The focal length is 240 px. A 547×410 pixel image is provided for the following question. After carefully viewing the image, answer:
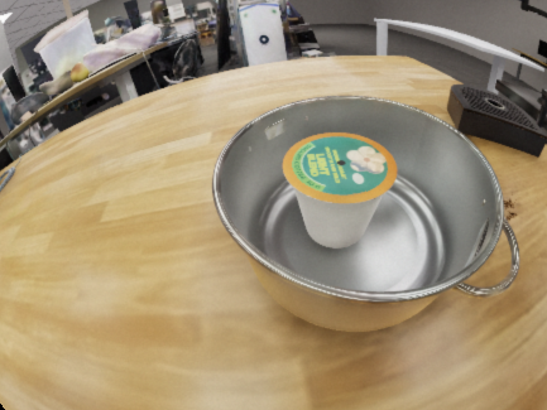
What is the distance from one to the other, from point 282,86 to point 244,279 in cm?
28.5

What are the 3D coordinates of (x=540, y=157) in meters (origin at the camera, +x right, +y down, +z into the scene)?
(0.307, -0.052, 0.143)

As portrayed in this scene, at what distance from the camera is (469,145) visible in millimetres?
84

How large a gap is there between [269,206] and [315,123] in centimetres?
5.9

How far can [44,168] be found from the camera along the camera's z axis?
0.964 ft

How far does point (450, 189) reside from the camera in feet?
0.343

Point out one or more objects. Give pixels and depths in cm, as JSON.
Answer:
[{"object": "metal pot", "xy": [331, 292], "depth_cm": 5.1}, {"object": "green lidded coffee pod", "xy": [349, 189], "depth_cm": 8.8}, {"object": "drip tray", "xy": [475, 101], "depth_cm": 17.4}]

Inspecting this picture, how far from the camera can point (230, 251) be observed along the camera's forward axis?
13.1 cm

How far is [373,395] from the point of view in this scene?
0.228 ft

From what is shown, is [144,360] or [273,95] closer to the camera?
[144,360]

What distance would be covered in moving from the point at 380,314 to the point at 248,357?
0.062 metres

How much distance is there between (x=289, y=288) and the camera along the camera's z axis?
0.224ft

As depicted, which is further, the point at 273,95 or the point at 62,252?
the point at 273,95

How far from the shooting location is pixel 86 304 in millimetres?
112

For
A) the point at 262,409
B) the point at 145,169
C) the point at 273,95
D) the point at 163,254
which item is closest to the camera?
the point at 262,409

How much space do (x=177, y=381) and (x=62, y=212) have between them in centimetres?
22.2

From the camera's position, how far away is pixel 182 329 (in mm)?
101

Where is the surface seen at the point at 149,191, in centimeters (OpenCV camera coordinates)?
(-10.5, -1.1, 18.2)
